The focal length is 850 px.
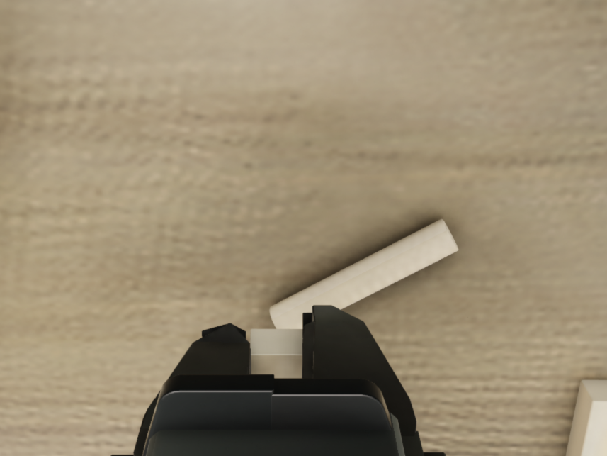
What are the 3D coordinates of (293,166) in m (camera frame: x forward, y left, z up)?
(0.202, 0.002, 0.015)

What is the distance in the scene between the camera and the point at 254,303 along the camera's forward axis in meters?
0.217

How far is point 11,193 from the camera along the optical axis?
203 mm

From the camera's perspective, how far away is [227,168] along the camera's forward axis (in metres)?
0.201

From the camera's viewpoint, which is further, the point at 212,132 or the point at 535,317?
the point at 535,317

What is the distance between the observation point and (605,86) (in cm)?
19.6

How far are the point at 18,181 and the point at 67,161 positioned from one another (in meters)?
0.013

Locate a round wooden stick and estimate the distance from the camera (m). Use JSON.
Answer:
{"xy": [420, 254], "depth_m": 0.203}

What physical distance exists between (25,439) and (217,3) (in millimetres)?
132

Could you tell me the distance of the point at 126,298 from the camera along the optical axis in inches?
8.49

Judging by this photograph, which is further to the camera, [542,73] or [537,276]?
[537,276]

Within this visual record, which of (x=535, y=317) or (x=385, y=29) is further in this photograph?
(x=535, y=317)

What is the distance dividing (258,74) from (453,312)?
0.080 metres

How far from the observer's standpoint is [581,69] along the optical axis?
194 mm

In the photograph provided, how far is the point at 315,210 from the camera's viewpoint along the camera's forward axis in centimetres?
20.7

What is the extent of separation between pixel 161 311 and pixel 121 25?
73mm

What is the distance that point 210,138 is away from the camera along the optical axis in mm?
198

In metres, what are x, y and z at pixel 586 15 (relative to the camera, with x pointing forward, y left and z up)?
(0.189, -0.062, 0.047)
